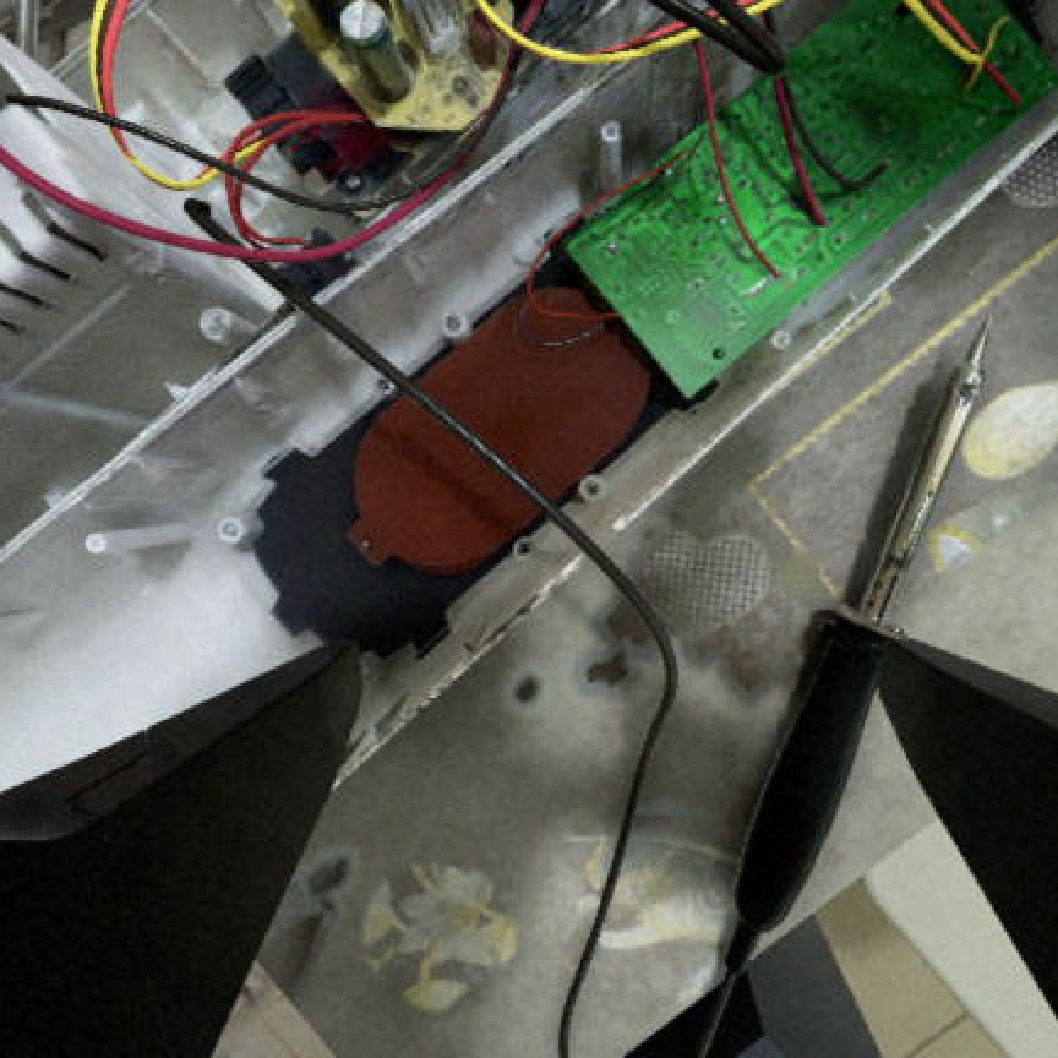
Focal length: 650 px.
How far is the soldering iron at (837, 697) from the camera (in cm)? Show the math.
Physical span ≈ 23.1 cm
Endpoints: (729, 969), (991, 313)
Span in pixels = √((991 − 729)² + (969 − 313)²) = 706 px
Depth = focal length × physical span ÷ span in pixels = 650 × 23.1 ÷ 706 = 21.3 cm
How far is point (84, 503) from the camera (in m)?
0.16
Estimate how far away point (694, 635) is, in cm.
22.8
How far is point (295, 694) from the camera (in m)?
0.09
